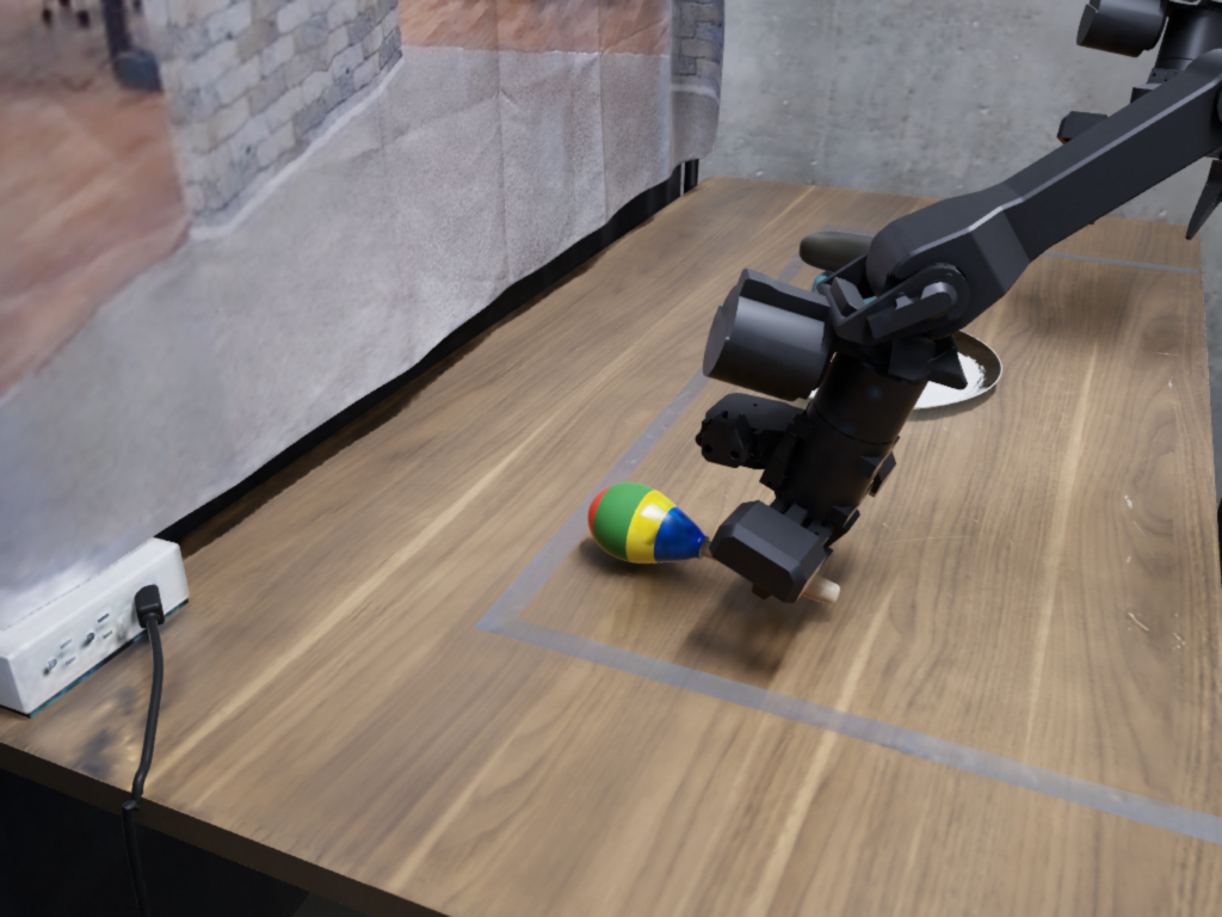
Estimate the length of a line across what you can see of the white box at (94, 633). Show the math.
Real span ~ 5.3 cm
Endpoints: (64, 592), (113, 657)
Apparent span = sqrt((113 - 64)**2 + (657 - 592)**2) = 81 px
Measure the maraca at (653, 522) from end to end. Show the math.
Real span ~ 7.8 cm
Endpoints: (588, 522), (695, 522)
Apparent span = 695 - 588 = 107 px
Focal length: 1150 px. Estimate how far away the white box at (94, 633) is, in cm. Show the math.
Depth = focal length * real span / apparent span = 1150 * 5.3 / 81 = 75.2 cm
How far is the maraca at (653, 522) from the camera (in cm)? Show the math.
Depth = focal length * real span / apparent span = 1150 * 7.8 / 107 = 83.8 cm
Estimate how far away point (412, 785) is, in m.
0.65
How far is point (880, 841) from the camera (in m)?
0.62
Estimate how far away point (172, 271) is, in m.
0.76
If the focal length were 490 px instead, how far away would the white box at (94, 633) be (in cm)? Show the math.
Depth = focal length * real span / apparent span = 490 * 5.3 / 81 = 32.1 cm
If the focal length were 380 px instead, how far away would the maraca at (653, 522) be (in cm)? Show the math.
Depth = focal length * real span / apparent span = 380 * 7.8 / 107 = 27.7 cm
